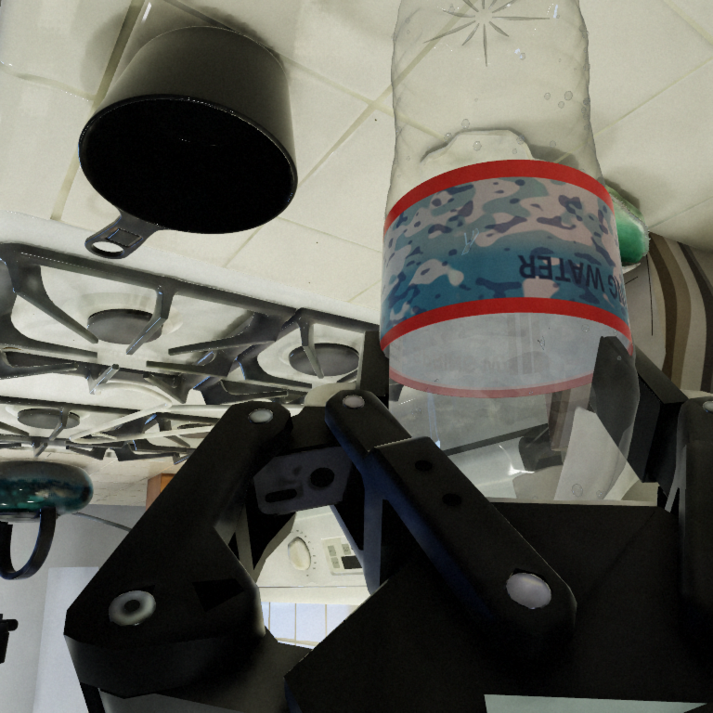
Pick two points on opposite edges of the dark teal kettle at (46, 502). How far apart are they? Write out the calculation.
Real size: about 16.7 cm
Opposite edges: (46, 461), (46, 557)
Apparent size = 557 - 461 = 96 px
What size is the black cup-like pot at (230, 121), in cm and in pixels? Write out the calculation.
Real size: about 9.1 cm
Opposite edges: (78, 150), (293, 128)
Apparent size = sqrt((293 - 78)^2 + (150 - 128)^2) = 216 px
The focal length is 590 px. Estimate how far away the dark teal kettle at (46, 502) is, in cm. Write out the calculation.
Distance from the camera = focal length * real size / apparent size = 590 * 16.7 / 96 = 102.6 cm
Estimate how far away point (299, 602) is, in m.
0.975
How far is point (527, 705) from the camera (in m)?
0.064
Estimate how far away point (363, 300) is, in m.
0.492
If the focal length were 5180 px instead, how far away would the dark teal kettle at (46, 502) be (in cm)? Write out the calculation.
Distance from the camera = focal length * real size / apparent size = 5180 * 16.7 / 96 = 901.1 cm
